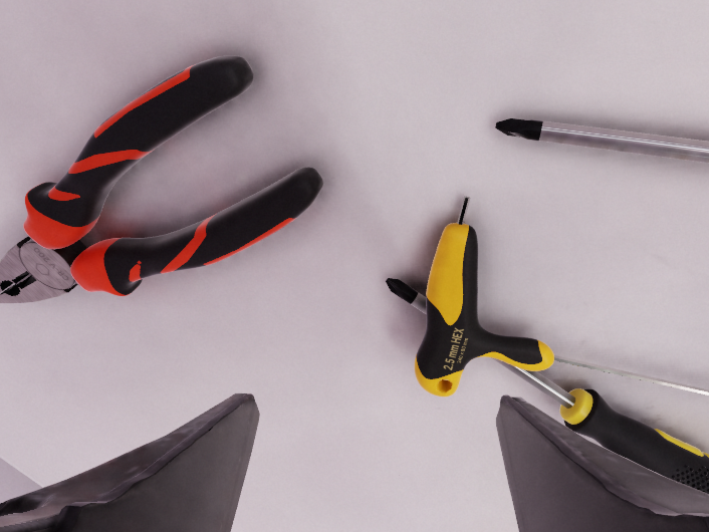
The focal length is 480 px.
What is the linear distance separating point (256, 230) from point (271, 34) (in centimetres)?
6.8

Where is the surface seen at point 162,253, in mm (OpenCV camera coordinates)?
(-80, -5, 210)

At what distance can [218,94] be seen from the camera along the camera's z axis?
0.537 feet

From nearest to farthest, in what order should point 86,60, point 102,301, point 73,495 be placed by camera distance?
point 73,495 → point 86,60 → point 102,301

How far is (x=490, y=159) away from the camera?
16.8cm

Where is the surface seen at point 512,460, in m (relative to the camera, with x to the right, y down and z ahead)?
(0.044, 0.054, 0.127)

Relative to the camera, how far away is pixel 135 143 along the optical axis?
18.1 cm

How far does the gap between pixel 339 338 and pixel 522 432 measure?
131 millimetres

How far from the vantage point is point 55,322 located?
0.295m

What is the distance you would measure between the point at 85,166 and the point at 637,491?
0.204 meters

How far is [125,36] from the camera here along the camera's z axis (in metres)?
0.182

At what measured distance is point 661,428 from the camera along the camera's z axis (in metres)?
0.216

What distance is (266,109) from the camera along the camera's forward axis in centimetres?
18.2

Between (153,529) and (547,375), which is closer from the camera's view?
(153,529)

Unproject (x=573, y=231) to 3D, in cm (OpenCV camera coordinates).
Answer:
(8.3, -1.3, 17.4)

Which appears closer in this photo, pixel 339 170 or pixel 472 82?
pixel 472 82

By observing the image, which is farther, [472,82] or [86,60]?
[86,60]

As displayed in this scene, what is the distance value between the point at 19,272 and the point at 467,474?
26.1 cm

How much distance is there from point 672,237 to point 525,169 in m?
0.059

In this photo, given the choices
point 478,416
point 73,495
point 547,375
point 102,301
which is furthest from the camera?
point 102,301

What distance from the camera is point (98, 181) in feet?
0.647

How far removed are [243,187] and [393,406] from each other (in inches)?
5.46

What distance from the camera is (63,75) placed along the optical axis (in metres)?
0.198
